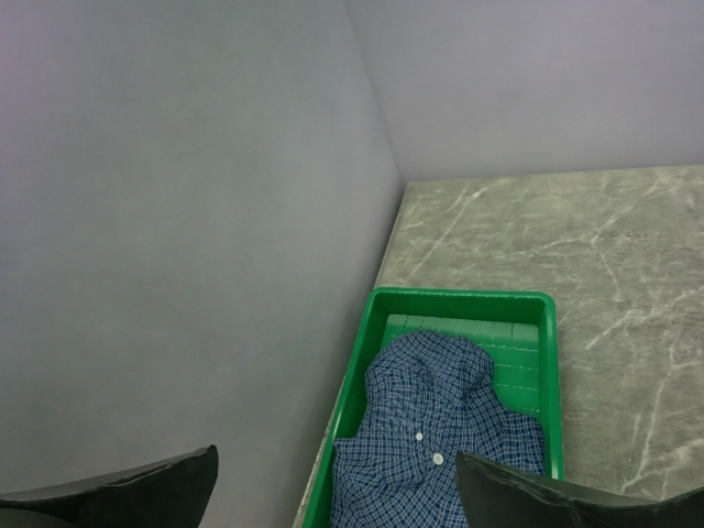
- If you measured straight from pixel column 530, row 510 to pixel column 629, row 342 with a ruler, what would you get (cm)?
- 47.3 cm
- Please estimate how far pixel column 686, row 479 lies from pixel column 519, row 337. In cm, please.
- 20.3 cm
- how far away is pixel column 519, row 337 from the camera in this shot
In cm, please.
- 48.5 cm
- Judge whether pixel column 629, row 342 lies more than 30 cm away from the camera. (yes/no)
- yes
